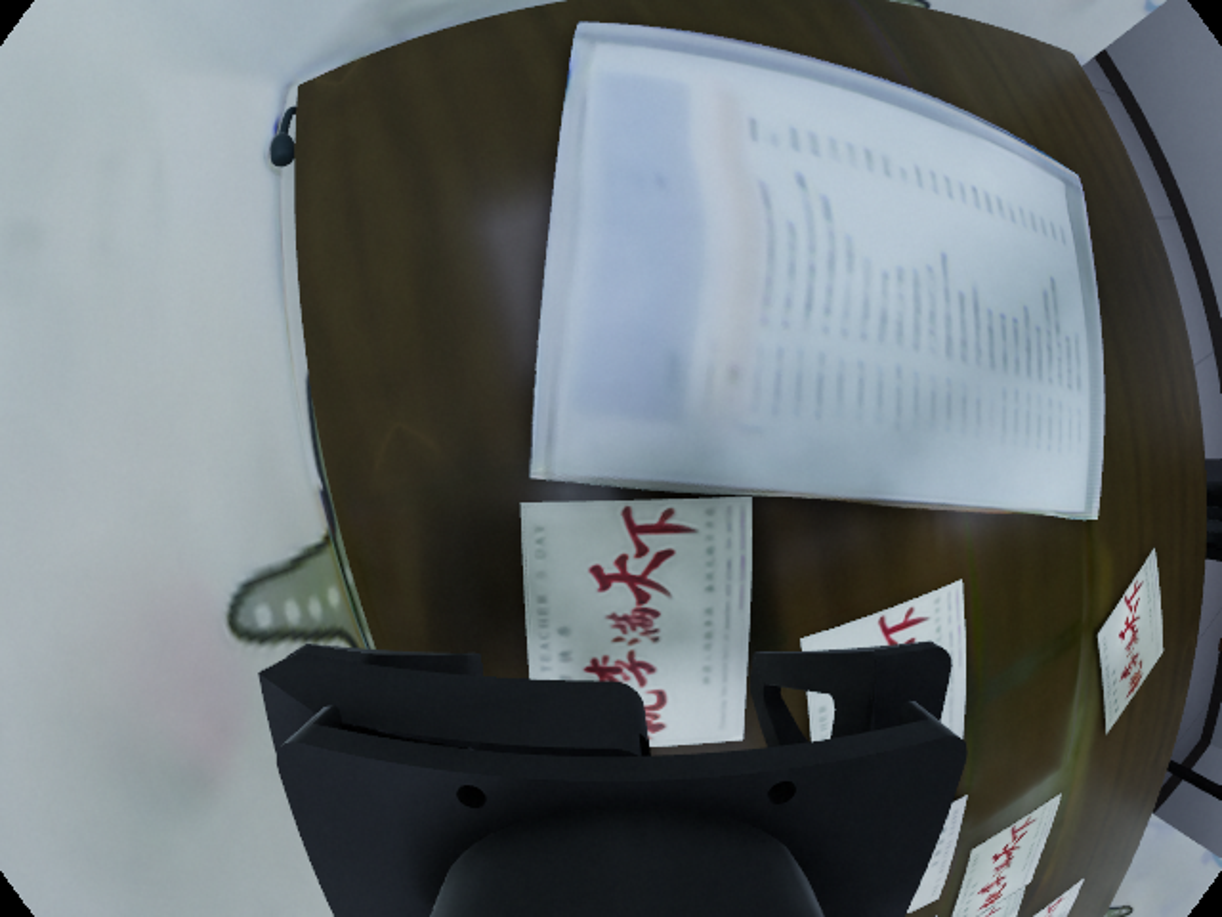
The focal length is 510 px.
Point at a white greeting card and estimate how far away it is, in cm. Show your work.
Location: (682, 560)
Edge pixels: (527, 626), (750, 620)
Size in pixels = sqrt((750 - 527)^2 + (626 - 620)^2) = 223 px
Actual size ≈ 9.0 cm
Depth = focal length * actual size / size in pixels = 510 * 9.0 / 223 = 20.6 cm
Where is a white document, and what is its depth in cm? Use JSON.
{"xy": [795, 358], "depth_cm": 19.2}
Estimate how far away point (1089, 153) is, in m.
0.203
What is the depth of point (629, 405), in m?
0.188
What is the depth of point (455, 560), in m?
0.193
